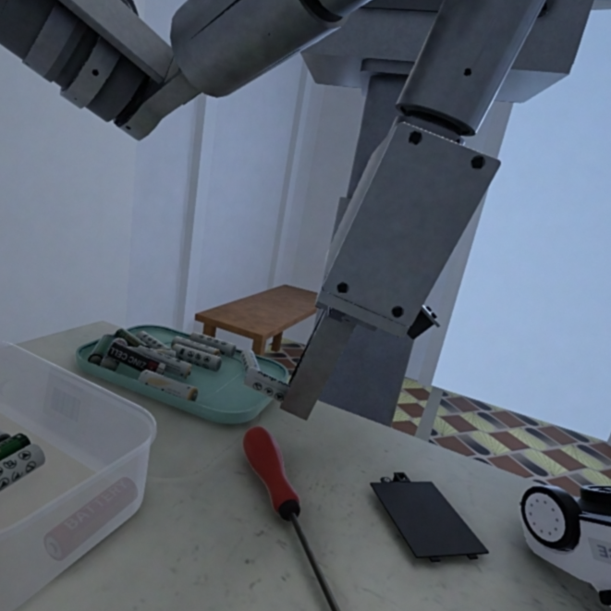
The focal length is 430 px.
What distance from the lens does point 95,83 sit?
0.340 m

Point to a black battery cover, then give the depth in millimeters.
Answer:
(437, 528), 254 millimeters

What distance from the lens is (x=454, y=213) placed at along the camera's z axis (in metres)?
0.190

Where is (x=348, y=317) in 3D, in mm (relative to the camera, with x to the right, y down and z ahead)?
(23, 7, 252)

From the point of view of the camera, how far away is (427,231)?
19.3 centimetres

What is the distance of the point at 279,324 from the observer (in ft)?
6.594

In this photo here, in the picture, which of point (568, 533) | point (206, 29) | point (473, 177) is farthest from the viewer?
point (206, 29)

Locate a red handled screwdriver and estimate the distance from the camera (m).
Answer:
(262,448), 0.268 m

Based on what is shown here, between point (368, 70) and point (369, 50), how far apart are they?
0.023 meters

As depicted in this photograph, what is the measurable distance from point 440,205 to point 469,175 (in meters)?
0.015

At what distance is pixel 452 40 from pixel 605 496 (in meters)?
0.245

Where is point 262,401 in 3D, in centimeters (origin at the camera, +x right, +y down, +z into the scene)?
(-3.6, 7.7, 34.3)

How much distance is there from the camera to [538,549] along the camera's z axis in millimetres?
256

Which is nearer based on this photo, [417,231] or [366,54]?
[417,231]

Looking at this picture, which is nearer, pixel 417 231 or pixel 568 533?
pixel 417 231

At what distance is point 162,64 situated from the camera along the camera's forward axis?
1.155ft

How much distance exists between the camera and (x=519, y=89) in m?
0.642

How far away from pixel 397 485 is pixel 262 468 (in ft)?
0.286

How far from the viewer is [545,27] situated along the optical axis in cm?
54.7
